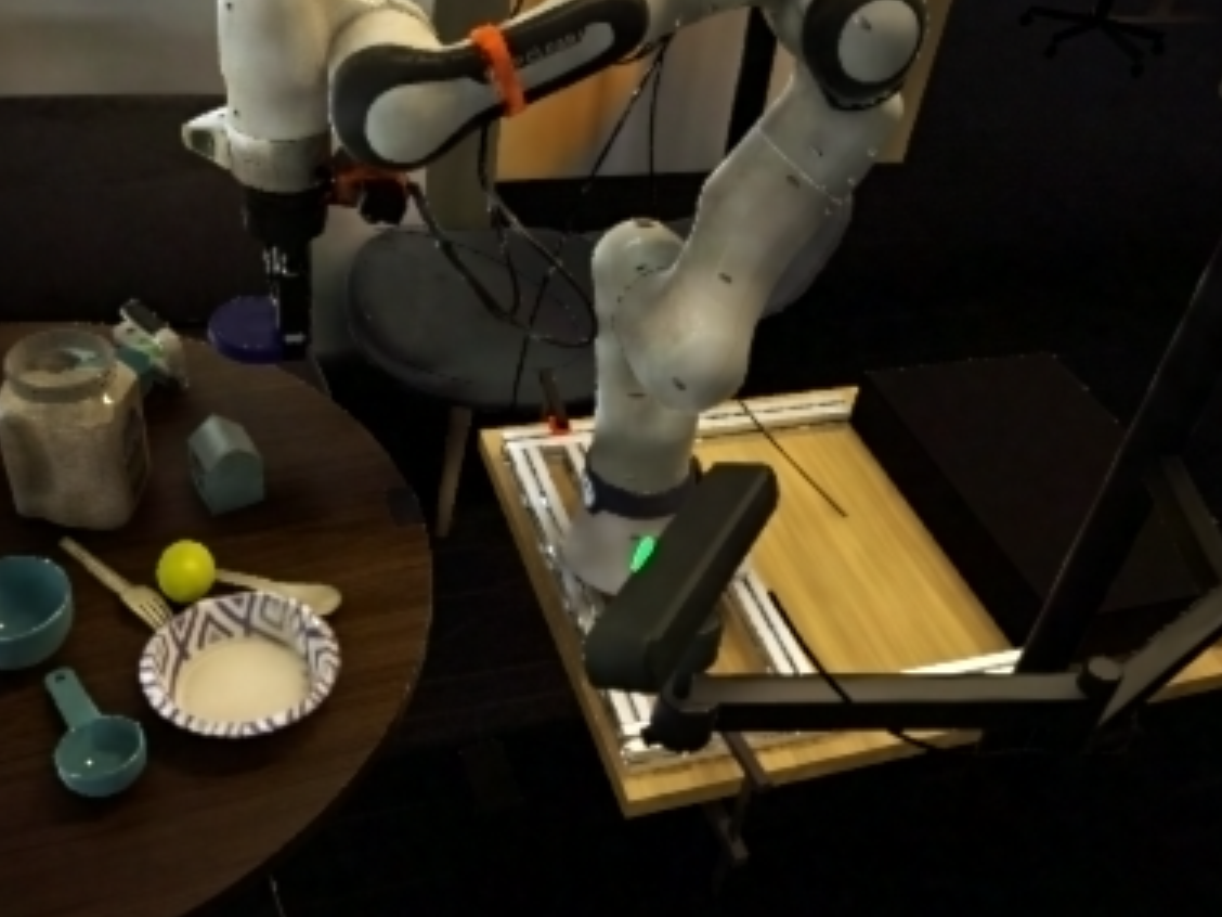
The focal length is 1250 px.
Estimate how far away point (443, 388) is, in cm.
245.5
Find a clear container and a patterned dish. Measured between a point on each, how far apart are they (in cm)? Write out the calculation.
Clear container: pixel (89, 440), depth ≈ 105.4 cm
Patterned dish: pixel (245, 668), depth ≈ 102.7 cm
Difference in the image plane ≈ 23.4 cm
Depth difference = 105.4 - 102.7 = 2.7 cm
Distance = sqrt(difference in the image plane^2 + depth difference^2) = sqrt(23.4^2 + 2.7^2) = 23.6 cm
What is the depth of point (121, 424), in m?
1.085
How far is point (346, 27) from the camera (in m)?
0.998
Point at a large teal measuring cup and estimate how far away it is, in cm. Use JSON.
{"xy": [24, 606], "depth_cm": 103.7}
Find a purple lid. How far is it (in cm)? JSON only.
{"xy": [242, 326], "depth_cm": 117.4}
